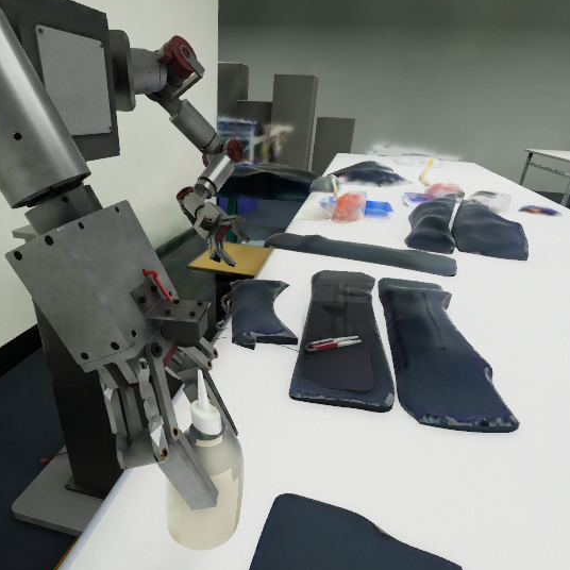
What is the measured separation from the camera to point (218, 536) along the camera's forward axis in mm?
309

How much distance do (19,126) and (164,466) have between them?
216 mm

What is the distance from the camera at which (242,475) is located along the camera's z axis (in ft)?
1.004

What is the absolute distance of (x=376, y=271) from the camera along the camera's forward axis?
47.22 inches

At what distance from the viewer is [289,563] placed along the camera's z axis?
1.211 ft

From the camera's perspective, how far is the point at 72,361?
975mm

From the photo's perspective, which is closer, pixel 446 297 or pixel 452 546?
pixel 452 546

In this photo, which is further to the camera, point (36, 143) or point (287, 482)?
point (287, 482)

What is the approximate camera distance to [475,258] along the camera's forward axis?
4.547 ft

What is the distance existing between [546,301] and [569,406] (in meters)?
0.483

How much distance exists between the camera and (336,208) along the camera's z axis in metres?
1.707

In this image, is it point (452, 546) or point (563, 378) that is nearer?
point (452, 546)

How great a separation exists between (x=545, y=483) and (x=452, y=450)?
0.353 ft

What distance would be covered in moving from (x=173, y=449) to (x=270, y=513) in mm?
241

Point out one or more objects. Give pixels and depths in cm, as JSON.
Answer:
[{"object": "red plastic bag", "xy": [345, 204], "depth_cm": 167.9}, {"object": "black fabric panel", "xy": [331, 295], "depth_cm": 91.5}]

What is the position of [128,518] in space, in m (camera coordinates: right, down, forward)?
(-0.170, 0.253, 0.401)

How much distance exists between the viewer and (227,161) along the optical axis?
1307 millimetres

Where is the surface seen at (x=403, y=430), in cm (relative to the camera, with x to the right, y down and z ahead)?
(16.8, 21.1, 58.4)
